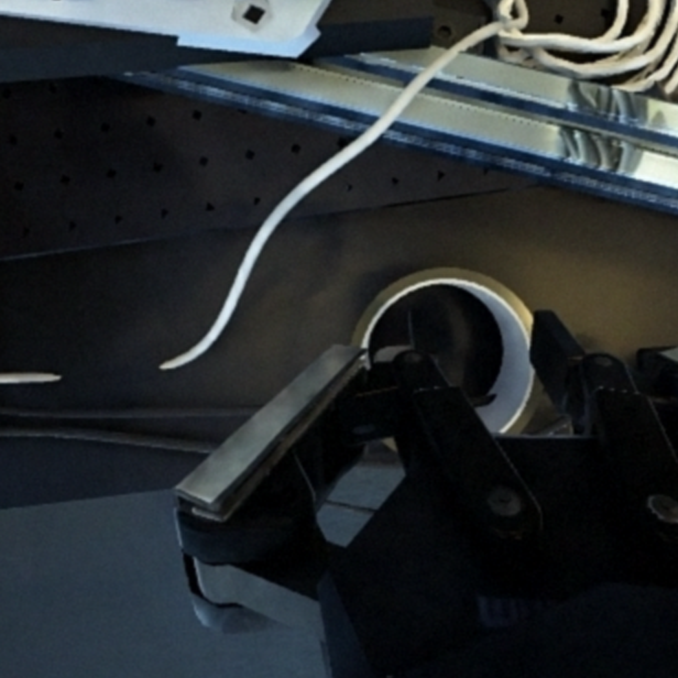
[INFO] pixel (x=63, y=105) depth value: 246 millimeters.
[INFO] pixel (x=541, y=94) range from camera: 175 millimeters.
[INFO] pixel (x=634, y=253) camera distance: 223 millimeters.
[INFO] camera depth of pixel (x=156, y=347): 266 millimeters.
